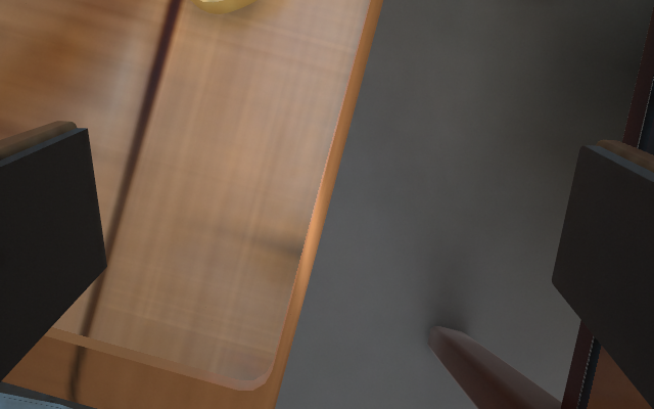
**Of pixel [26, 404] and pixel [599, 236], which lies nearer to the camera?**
pixel [599, 236]

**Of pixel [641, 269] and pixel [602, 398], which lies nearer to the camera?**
pixel [641, 269]

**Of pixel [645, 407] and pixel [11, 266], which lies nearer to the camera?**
pixel [11, 266]

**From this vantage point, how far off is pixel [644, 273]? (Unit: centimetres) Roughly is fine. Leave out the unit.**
7

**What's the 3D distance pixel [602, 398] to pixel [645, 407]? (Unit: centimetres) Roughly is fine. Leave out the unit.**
3

